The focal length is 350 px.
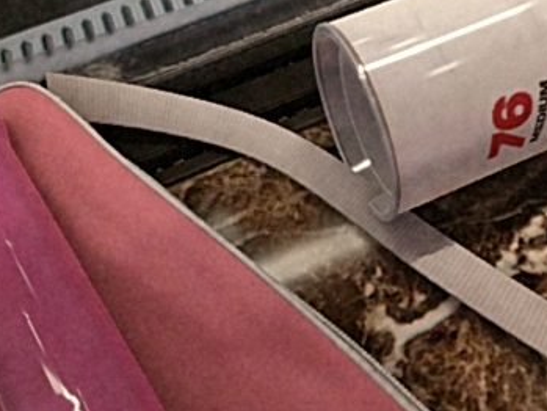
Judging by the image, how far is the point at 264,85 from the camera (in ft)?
0.602

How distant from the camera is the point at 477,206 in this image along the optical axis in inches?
5.14

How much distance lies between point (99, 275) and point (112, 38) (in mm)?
147

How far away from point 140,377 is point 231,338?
0.024 meters

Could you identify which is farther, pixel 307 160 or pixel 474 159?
pixel 307 160

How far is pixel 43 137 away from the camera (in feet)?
0.492

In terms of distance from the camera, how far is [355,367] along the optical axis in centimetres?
9.0

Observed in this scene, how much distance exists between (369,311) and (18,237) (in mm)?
107

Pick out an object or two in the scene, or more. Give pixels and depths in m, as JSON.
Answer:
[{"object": "pink badminton racket", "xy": [86, 400], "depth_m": 0.080}]

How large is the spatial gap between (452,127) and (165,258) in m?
0.094

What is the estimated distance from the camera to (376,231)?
130 mm

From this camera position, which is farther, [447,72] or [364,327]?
[364,327]

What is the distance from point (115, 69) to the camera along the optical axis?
0.672 ft

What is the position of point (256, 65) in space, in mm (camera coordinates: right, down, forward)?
(-5, -71, 192)

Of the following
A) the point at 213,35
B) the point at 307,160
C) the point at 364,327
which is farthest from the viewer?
the point at 213,35

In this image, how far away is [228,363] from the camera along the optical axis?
0.102 meters

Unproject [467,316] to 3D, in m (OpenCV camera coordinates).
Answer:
(0.073, 0.041, 0.114)

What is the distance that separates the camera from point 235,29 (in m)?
0.200
